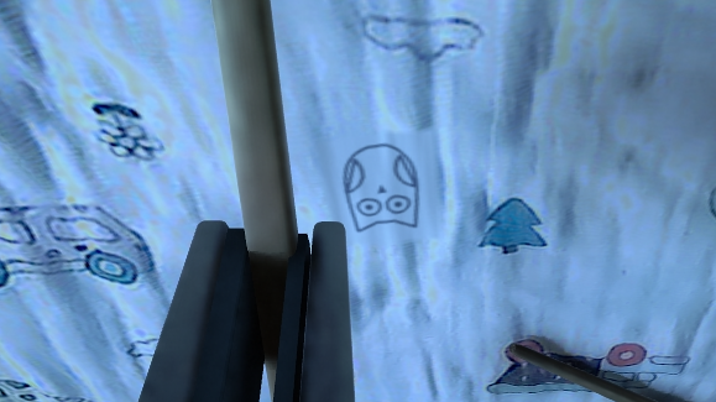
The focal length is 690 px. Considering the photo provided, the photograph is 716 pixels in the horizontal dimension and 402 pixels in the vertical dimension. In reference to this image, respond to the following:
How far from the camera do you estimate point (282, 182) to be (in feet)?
0.253

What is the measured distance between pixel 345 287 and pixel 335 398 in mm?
15

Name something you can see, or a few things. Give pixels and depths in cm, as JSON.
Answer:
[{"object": "wooden chopstick", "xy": [266, 250], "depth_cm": 8.3}]

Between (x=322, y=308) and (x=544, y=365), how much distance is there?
0.453 feet

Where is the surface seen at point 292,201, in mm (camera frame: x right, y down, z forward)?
(-8, 0, 81)

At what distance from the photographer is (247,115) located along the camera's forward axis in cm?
7.1

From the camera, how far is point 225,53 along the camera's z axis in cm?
6.6

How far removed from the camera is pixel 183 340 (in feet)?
0.242

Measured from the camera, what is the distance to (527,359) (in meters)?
0.195

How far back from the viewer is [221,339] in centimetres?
7.5

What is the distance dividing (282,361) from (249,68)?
0.031 metres

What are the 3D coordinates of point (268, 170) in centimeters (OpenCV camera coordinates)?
(-1.0, -0.3, 7.5)

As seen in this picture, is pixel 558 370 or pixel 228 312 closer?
pixel 228 312

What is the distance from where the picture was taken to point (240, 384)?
7.9 cm

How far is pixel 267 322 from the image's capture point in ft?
0.303

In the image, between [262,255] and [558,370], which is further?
[558,370]

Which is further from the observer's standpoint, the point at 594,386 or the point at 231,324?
the point at 594,386
